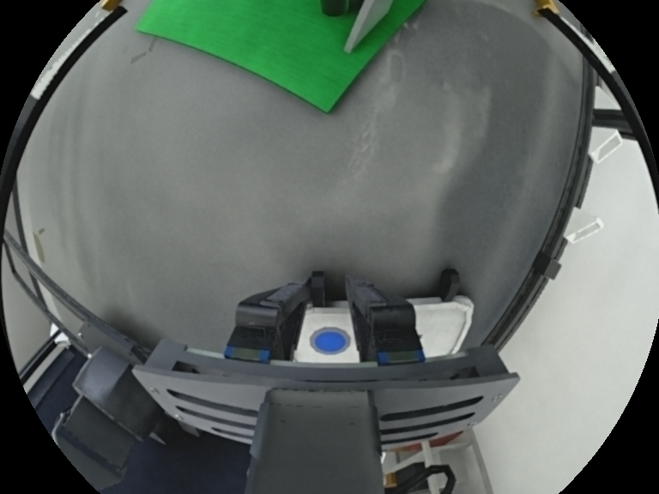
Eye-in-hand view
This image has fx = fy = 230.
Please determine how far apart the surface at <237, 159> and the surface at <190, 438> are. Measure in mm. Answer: 492 millimeters
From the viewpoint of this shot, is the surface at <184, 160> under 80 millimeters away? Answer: no
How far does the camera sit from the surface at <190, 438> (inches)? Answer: 11 inches
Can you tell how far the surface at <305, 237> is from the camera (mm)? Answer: 160 millimeters
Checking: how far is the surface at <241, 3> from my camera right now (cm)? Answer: 9 centimeters
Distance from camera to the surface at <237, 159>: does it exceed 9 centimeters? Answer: yes
